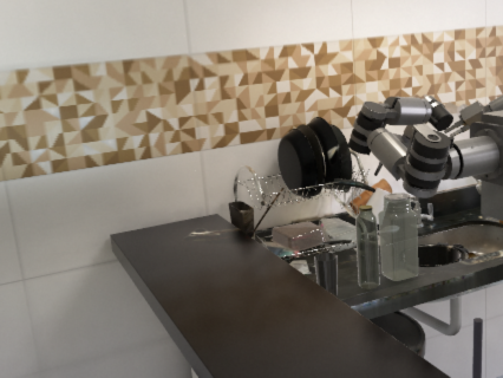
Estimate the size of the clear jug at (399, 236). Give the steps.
True size ≈ 26.5 cm
Edges: (399, 200), (399, 280)
Size in pixels = 280 - 200 = 80 px
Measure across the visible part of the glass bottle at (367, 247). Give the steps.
True size ≈ 27.1 cm
Edges: (365, 205), (369, 289)
Size in pixels = sqrt((369 - 365)^2 + (289 - 205)^2) = 84 px
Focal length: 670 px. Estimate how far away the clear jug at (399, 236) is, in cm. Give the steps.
Distance from the camera = focal length * true size / size in pixels = 670 * 26.5 / 80 = 221.9 cm
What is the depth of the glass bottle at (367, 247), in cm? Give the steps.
Distance from the camera = focal length * true size / size in pixels = 670 * 27.1 / 84 = 216.2 cm
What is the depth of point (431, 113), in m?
2.095
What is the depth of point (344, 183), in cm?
226.8
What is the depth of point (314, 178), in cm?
226.5
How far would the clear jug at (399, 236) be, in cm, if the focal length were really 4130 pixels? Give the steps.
Distance from the camera = focal length * true size / size in pixels = 4130 * 26.5 / 80 = 1368.1 cm
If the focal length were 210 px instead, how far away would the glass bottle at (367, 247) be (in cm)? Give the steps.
Distance from the camera = focal length * true size / size in pixels = 210 * 27.1 / 84 = 67.8 cm
